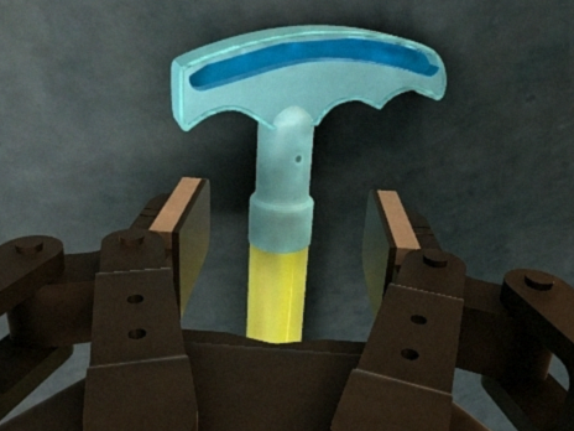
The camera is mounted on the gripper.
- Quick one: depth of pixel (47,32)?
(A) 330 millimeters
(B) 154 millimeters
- (B) 154 millimeters
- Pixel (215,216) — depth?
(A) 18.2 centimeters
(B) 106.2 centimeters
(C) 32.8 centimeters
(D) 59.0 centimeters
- (A) 18.2 centimeters
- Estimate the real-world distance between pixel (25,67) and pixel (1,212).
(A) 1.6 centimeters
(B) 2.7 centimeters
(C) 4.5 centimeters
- (C) 4.5 centimeters
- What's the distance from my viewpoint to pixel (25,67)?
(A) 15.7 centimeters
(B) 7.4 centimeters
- (A) 15.7 centimeters
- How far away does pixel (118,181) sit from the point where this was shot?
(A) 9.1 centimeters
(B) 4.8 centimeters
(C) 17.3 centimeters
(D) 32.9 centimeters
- (C) 17.3 centimeters
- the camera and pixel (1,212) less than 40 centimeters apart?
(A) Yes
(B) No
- (A) Yes
